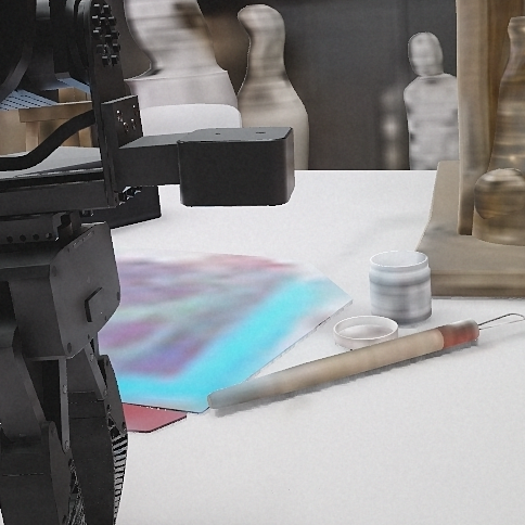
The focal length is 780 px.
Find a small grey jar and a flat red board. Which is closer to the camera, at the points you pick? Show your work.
Small grey jar: pixel (395, 280), depth ≈ 68.6 cm
Flat red board: pixel (137, 422), depth ≈ 55.6 cm
Comparison: 55.6 < 68.6
Closer: flat red board
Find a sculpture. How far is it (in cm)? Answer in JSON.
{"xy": [510, 171], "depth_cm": 81.8}
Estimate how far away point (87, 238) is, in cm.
36.9
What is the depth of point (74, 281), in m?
0.350
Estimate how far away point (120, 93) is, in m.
0.353
